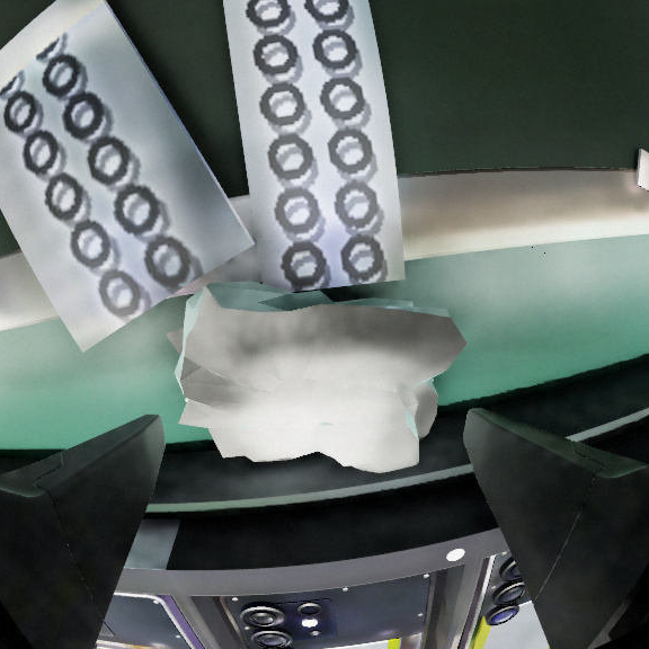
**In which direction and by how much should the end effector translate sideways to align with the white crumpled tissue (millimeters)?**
I'd say 12mm to the right.

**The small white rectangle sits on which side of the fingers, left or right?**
Right, that's it.

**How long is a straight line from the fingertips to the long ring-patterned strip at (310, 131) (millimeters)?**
89mm.

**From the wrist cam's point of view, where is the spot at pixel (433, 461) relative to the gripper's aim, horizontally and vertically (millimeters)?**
About 42mm to the right and 22mm down.

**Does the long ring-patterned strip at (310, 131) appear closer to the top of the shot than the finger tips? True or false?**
True.

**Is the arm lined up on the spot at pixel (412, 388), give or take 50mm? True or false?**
True

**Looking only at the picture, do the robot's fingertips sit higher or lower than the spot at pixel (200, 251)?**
The robot's fingertips are lower in the picture.

